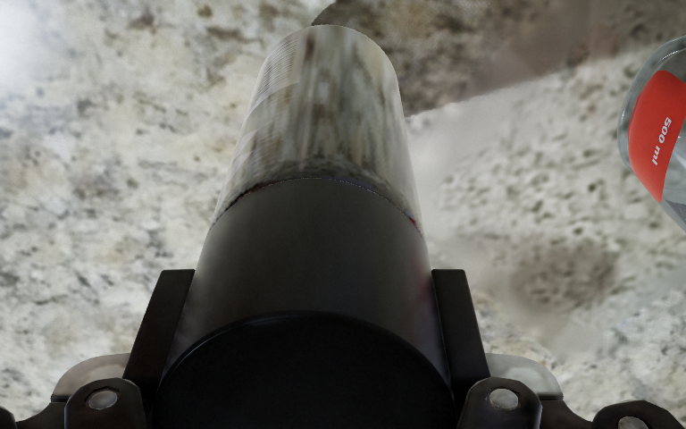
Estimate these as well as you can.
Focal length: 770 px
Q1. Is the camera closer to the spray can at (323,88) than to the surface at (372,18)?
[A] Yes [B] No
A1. [A]

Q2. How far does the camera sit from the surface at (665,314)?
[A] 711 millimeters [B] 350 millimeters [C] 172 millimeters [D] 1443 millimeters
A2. [B]

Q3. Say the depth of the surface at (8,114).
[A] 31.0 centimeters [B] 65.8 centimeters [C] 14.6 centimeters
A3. [A]

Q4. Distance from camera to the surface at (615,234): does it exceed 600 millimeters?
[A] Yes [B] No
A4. [B]

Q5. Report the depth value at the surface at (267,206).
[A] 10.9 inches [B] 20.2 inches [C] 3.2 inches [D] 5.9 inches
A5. [D]

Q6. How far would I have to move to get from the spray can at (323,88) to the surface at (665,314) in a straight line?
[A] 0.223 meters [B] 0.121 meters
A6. [A]

